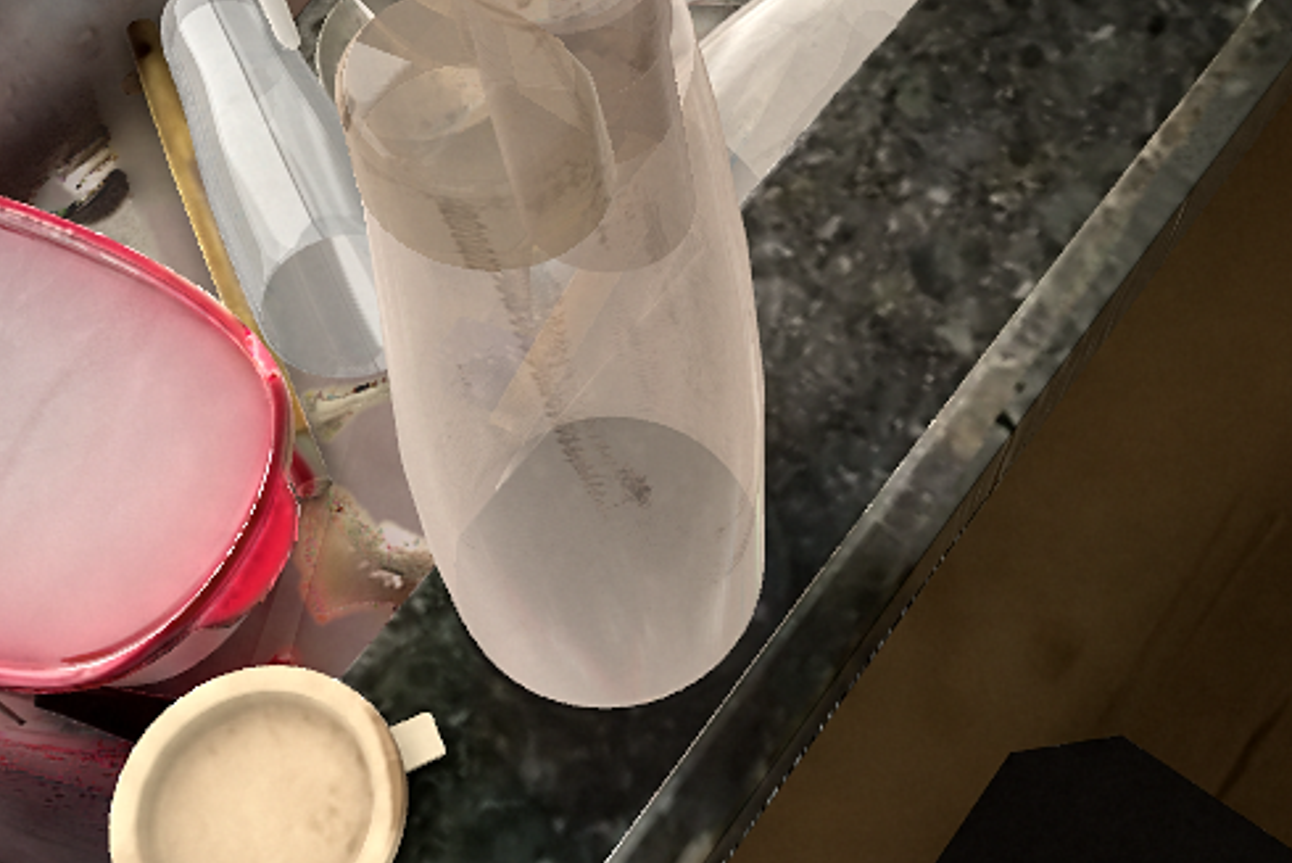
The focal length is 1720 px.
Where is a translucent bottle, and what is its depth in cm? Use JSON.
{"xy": [573, 141], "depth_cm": 28.2}
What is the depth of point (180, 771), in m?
0.468
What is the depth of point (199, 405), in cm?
56.1
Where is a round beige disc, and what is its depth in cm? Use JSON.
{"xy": [264, 750], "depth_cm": 47.1}
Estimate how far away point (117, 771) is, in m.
0.594
